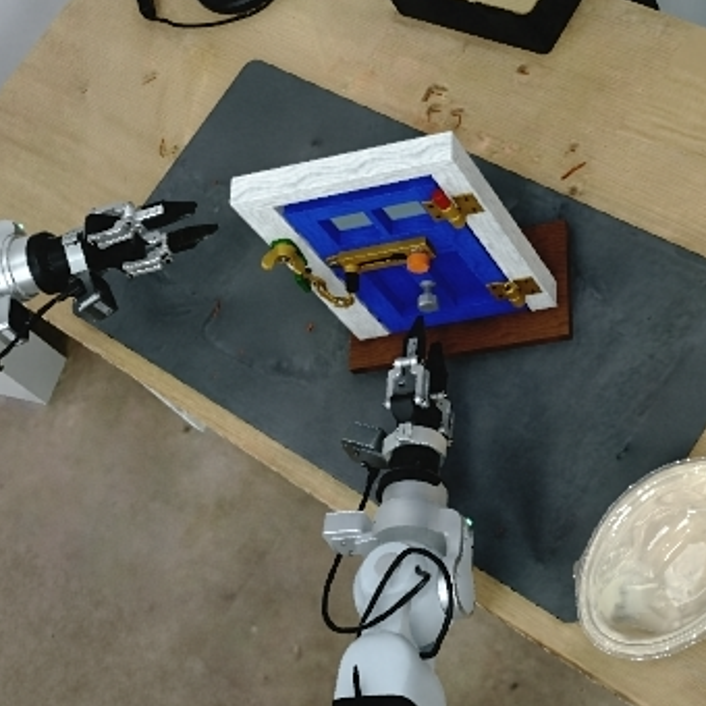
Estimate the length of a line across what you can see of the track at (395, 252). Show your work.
Real size: about 9.9 cm
Edge pixels: (340, 263), (433, 246)
Apparent size = sqrt((433 - 340)^2 + (263 - 246)^2) = 95 px
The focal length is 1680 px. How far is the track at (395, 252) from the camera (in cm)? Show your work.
Distance = focal length * real size / apparent size = 1680 * 9.9 / 95 = 175.1 cm
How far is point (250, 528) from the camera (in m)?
2.729
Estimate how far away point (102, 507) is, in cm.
287.0
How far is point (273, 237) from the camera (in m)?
1.683
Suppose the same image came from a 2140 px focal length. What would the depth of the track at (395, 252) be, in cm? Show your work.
Distance = focal length * real size / apparent size = 2140 * 9.9 / 95 = 223.0 cm
